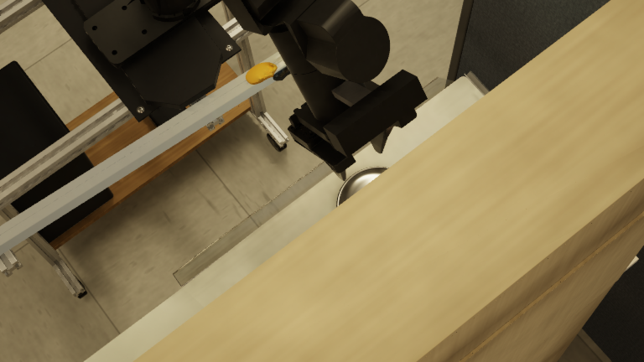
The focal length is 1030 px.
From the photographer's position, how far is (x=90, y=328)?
1.80m

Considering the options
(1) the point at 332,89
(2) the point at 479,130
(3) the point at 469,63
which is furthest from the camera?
(3) the point at 469,63

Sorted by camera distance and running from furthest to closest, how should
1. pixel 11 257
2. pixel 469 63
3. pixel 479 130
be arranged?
pixel 469 63, pixel 11 257, pixel 479 130

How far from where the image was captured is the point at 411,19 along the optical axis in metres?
1.99

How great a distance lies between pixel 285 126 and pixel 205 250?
86.3 cm

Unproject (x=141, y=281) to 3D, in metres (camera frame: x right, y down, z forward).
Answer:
(-0.319, 0.177, 1.829)

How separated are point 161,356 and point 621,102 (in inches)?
13.50

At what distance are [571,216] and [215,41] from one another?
595 mm

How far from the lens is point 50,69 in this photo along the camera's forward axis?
199.8cm

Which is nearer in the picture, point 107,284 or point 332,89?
point 332,89

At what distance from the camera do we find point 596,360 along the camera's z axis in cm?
173.0

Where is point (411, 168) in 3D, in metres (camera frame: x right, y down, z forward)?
(0.059, -0.008, 0.679)

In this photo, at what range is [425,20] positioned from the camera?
1990mm

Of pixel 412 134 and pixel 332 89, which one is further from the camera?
pixel 412 134

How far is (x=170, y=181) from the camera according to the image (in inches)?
74.66

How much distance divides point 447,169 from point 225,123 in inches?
46.83

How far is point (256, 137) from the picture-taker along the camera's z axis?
1.92m

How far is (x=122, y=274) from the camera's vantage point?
1.83m

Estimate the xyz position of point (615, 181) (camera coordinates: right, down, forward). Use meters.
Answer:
(0.190, 0.000, 0.668)

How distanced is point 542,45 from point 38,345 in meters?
1.02

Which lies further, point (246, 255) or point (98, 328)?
point (98, 328)

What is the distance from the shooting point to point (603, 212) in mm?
664

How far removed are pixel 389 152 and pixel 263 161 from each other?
769 millimetres
